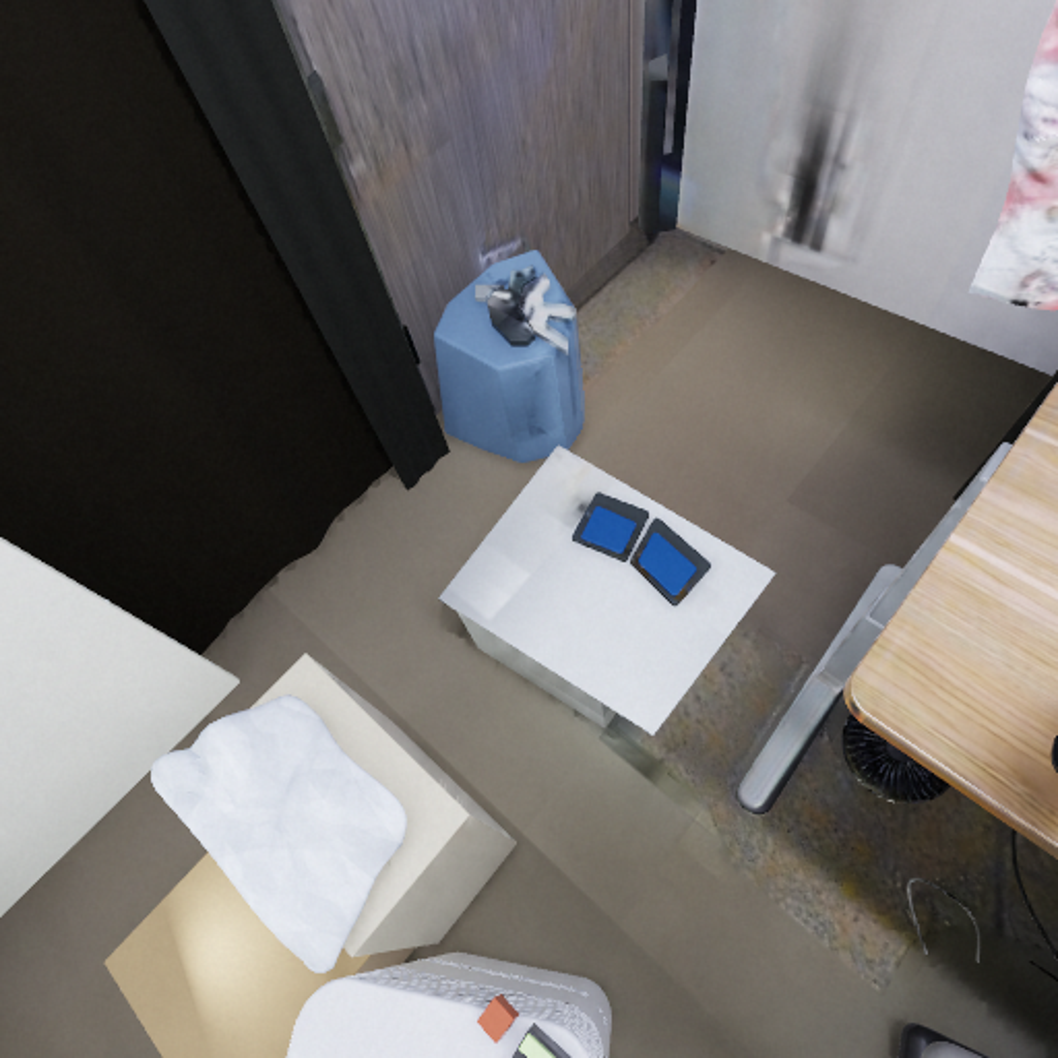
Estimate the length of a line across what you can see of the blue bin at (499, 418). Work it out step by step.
Actual size ≈ 36.3 cm
Opposite edges: (438, 367), (580, 350)
Apparent size = sqrt((580 - 438)^2 + (367 - 350)^2) = 143 px
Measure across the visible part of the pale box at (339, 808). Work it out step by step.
Actual size ≈ 33.9 cm
Opposite edges: (245, 902), (408, 740)
Apparent size = sqrt((408 - 245)^2 + (902 - 740)^2) = 230 px
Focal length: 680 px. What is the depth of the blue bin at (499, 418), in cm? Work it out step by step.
Distance = focal length * actual size / apparent size = 680 * 36.3 / 143 = 172.6 cm
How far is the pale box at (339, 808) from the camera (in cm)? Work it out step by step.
Distance = focal length * actual size / apparent size = 680 * 33.9 / 230 = 100.2 cm
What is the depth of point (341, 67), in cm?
124.8
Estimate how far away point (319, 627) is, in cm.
172.5
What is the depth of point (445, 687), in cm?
160.3
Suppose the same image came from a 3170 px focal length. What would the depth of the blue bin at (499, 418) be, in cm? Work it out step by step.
Distance = focal length * actual size / apparent size = 3170 * 36.3 / 143 = 804.7 cm
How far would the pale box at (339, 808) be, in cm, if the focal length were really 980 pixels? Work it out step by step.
Distance = focal length * actual size / apparent size = 980 * 33.9 / 230 = 144.4 cm
